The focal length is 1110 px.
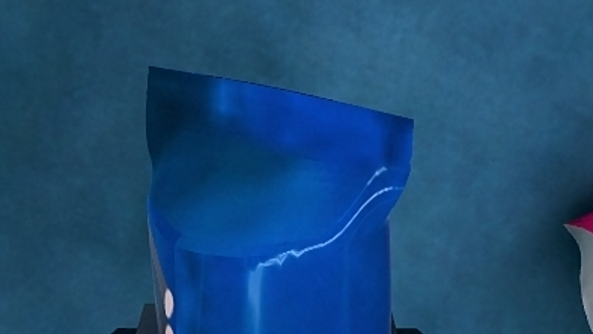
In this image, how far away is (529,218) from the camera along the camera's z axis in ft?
1.042

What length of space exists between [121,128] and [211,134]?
114mm

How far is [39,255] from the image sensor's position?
0.316 meters

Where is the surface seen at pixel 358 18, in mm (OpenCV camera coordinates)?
(17, -40, 297)

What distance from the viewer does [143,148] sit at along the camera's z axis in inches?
12.06

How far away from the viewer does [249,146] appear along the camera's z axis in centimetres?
18.9

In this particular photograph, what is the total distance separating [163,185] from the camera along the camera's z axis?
19.1cm

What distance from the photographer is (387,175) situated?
17.6 centimetres

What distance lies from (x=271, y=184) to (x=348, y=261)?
0.71 inches

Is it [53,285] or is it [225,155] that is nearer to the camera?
[225,155]

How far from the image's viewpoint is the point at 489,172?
31.2cm

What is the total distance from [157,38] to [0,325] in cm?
9.8

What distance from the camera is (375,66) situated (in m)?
0.301

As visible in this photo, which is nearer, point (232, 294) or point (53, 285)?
point (232, 294)

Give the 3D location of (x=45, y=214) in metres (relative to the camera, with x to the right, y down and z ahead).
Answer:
(-0.071, 0.013, 0.312)

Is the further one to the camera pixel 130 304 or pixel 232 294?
pixel 130 304

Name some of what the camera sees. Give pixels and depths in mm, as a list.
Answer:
- blue snack packet (226,158): 189 mm
